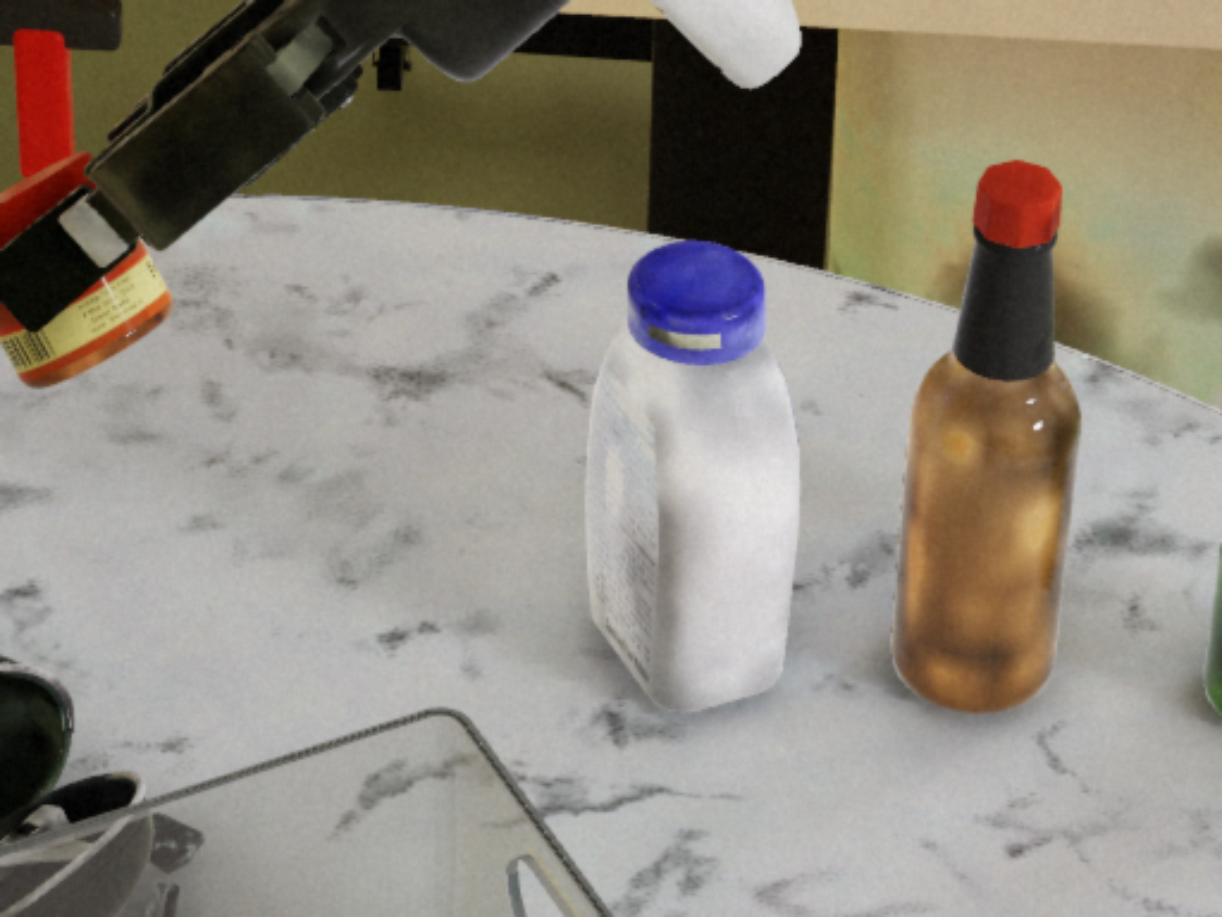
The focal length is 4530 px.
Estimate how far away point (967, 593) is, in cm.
133.3
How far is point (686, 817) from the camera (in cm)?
132.6
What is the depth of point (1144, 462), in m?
1.464
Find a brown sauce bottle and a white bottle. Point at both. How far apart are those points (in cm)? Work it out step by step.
Brown sauce bottle: at (998, 385), depth ≈ 129.7 cm
White bottle: at (688, 574), depth ≈ 132.0 cm
Offset across the image ≈ 10.4 cm
Depth offset = 132.0 − 129.7 = 2.3 cm
Total distance = √(offset across the image² + depth offset²) = √(10.4² + 2.3²) = 10.7 cm
